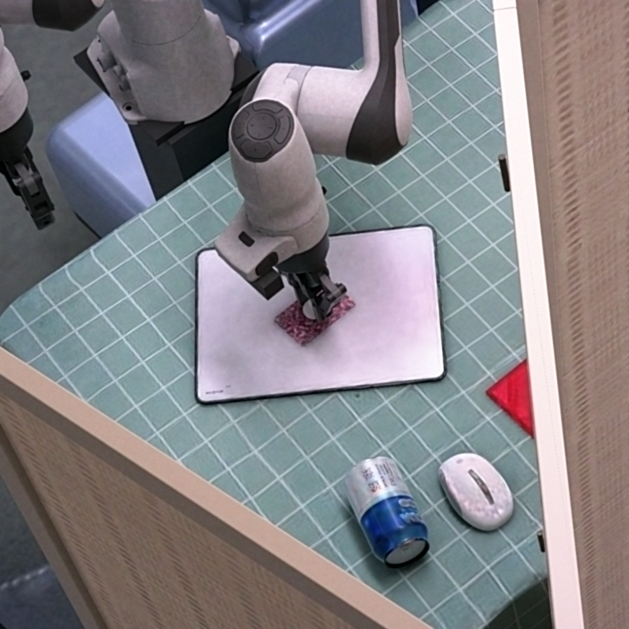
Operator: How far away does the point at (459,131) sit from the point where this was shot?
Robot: 2.35 metres
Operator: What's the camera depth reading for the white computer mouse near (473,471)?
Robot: 2.03 metres
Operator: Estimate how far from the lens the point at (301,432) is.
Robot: 2.14 metres
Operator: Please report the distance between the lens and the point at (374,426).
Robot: 2.13 metres
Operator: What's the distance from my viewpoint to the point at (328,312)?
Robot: 2.15 metres
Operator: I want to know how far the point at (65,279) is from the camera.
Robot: 2.31 metres
